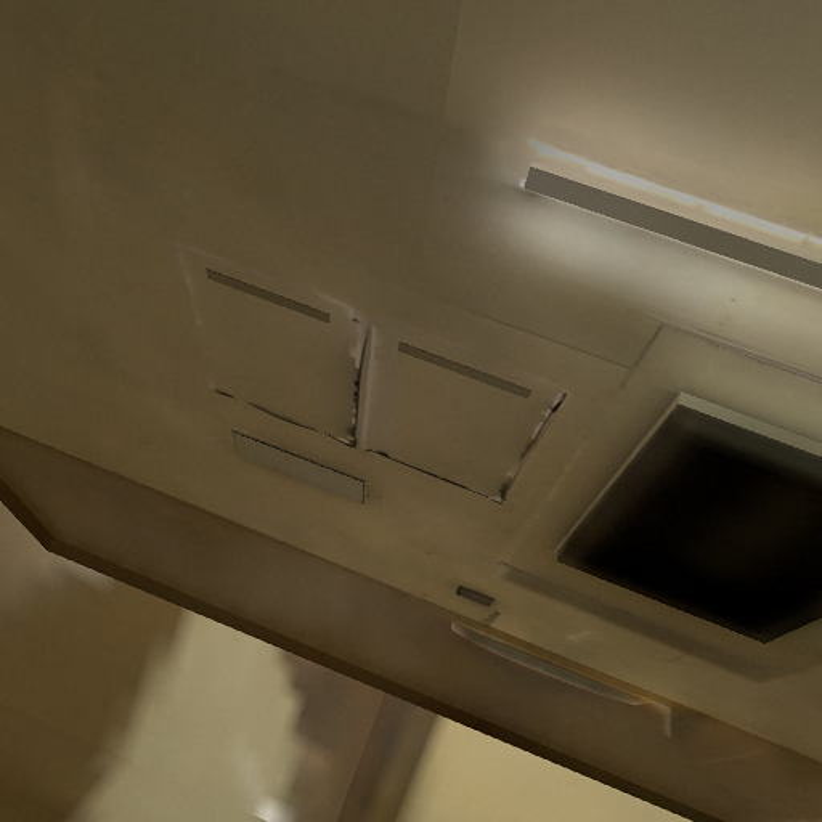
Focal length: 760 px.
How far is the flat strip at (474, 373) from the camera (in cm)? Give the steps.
True span ≈ 14.5 cm
Edges: (398, 345), (529, 394)
Apparent span = √((529 - 398)² + (394 - 345)²) = 140 px
Distance from the camera = focal length · true span / apparent span = 760 · 14.5 / 140 = 78.7 cm
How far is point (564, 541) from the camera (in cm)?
100.5
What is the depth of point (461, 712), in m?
2.179
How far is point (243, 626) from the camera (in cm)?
223.9
